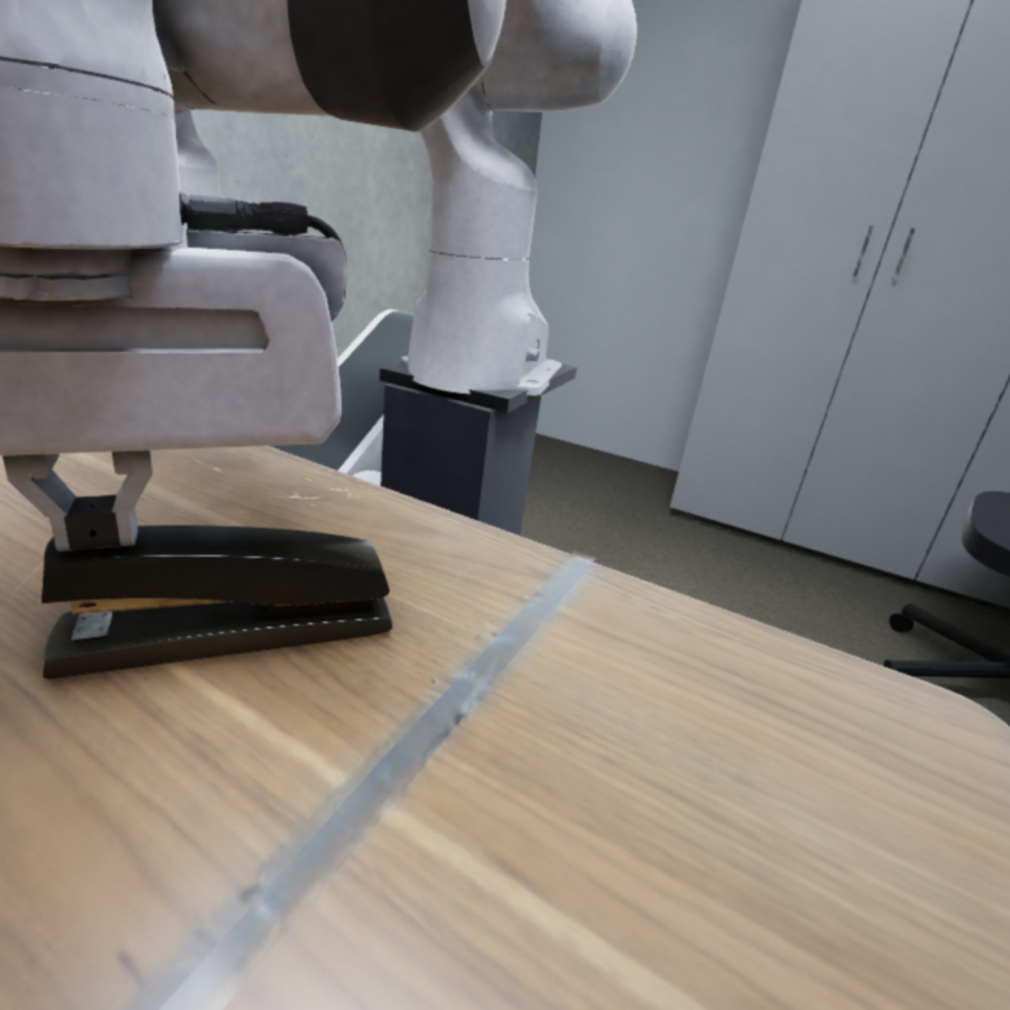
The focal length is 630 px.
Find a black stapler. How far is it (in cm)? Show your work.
Pixel: (332, 583)
Edge pixels: (70, 605), (381, 564)
Size in the image = sqrt((381 - 70)^2 + (605 - 564)^2) = 314 px
True size: about 13.7 cm
Depth = focal length * true size / size in the image = 630 * 13.7 / 314 = 27.5 cm
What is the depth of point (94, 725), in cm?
25.1
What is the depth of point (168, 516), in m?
0.409
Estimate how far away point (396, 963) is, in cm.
18.1
